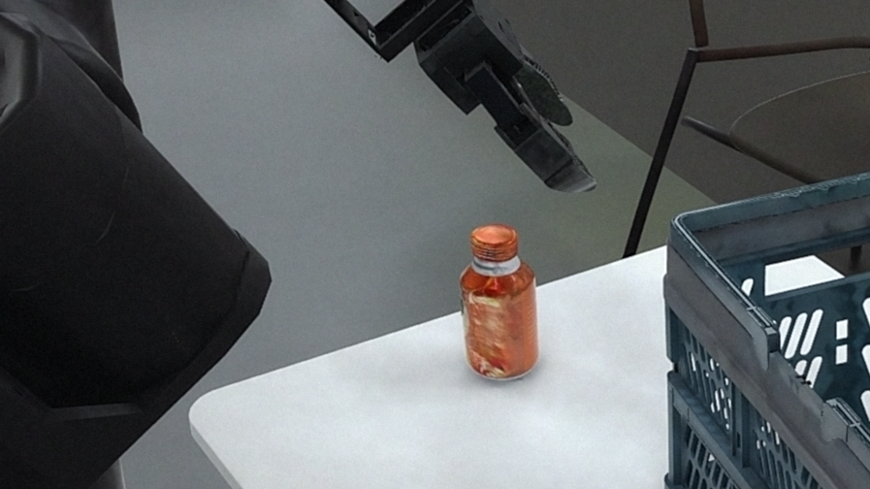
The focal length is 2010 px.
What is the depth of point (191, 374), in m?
0.724
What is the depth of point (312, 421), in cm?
170.5
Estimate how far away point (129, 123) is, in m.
0.707
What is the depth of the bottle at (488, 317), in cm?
171.9
